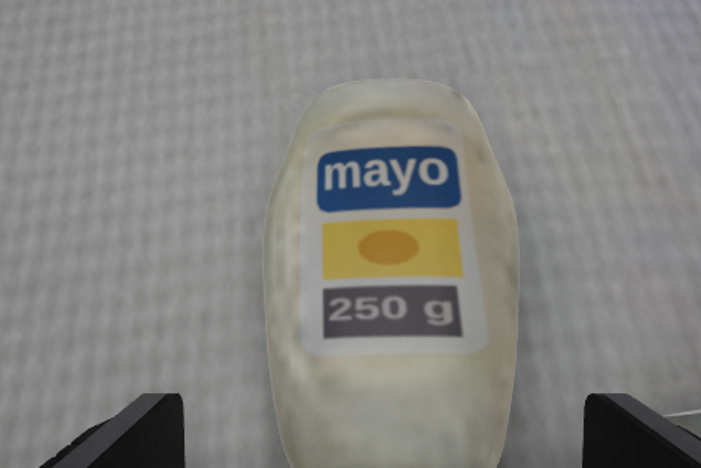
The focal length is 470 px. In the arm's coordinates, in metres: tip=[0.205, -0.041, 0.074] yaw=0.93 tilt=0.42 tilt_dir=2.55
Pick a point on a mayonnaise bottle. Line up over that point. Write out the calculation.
Mayonnaise bottle: at (428, 223)
Going straight down, the gripper lands at: (381, 425)
Error right in the picture ~ 0.015 m
Error up in the picture ~ 0.051 m
Picture right, in the arm's axes = (cos(yaw), sin(yaw)) = (cos(0.93), sin(0.93)) = (0.598, 0.802)
Picture up, in the arm's axes = (-sin(yaw), cos(yaw)) = (-0.802, 0.598)
Move = error right * picture right + error up * picture up = 0.015 * (0.598, 0.802) + 0.051 * (-0.802, 0.598) = (-0.032, 0.043) m
Target = tip + move = (0.205, -0.041) + (-0.032, 0.043) = (0.173, 0.002) m
Length of the move = sqrt((-0.032)**2 + 0.043**2) = 0.054 m
Lined up before moving (within 0.02 m)? 0.054 >= 0.02, so no
